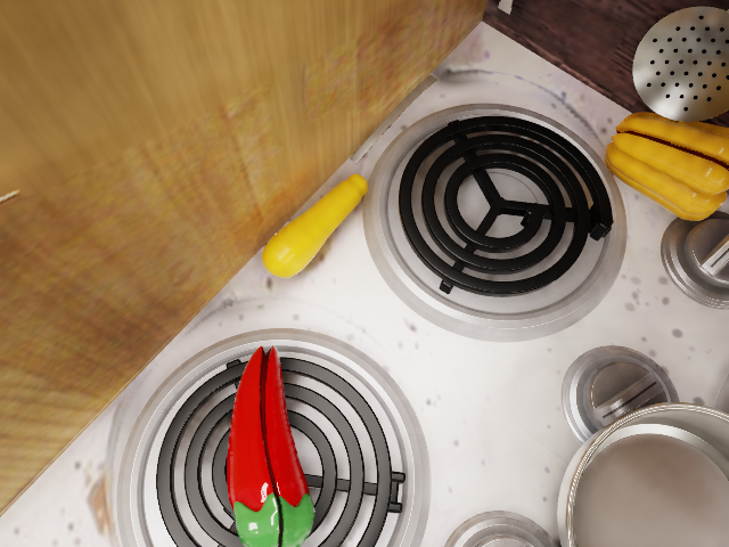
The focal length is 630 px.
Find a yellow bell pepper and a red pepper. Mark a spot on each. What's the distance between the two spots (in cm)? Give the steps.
Yellow bell pepper: pixel (681, 149), depth ≈ 30.9 cm
Red pepper: pixel (255, 465), depth ≈ 24.0 cm
Difference in the image plane ≈ 23.9 cm
Depth difference = 30.9 - 24.0 = 6.9 cm
Straight-line distance = √(difference in the image plane² + depth difference²) = √(23.9² + 6.9²) = 24.9 cm
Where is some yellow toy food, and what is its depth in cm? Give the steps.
Pixel: (326, 219)
Edges: (268, 272), (363, 177)
Size in the image = √((363 - 268)² + (272 - 177)²) = 134 px
Actual size ≈ 7.1 cm
Depth = focal length × actual size / size in the image = 630 × 7.1 / 134 = 33.4 cm
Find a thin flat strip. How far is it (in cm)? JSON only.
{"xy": [359, 152], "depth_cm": 34.7}
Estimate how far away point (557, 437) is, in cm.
29.4
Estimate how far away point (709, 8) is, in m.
0.285
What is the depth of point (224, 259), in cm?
30.0
